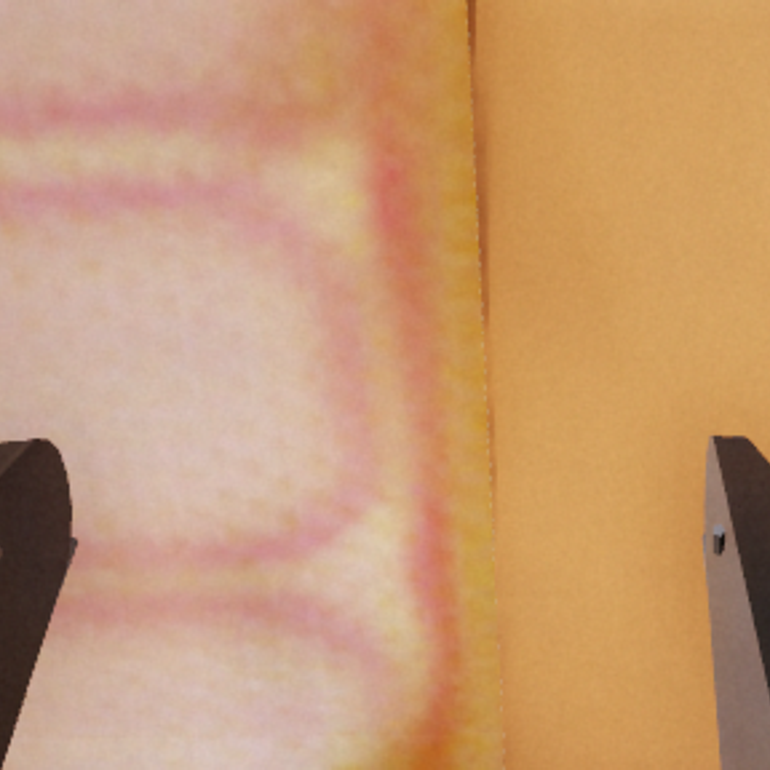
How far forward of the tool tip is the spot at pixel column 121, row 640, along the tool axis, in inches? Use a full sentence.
Looking down the gripper's axis, the fingertips are behind the spot at pixel column 121, row 640 by 0.4 in.

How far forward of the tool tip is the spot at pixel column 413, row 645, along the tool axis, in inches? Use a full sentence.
Looking down the gripper's axis, the fingertips are behind the spot at pixel column 413, row 645 by 0.5 in.

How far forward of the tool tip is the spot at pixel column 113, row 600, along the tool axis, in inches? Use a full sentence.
Looking down the gripper's axis, the fingertips are behind the spot at pixel column 113, row 600 by 0.4 in.

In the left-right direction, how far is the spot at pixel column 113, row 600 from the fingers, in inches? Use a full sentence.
Measured sideways from the fingers, the position of the spot at pixel column 113, row 600 is 0.8 in to the left.

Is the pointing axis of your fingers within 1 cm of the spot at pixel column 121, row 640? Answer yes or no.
No.

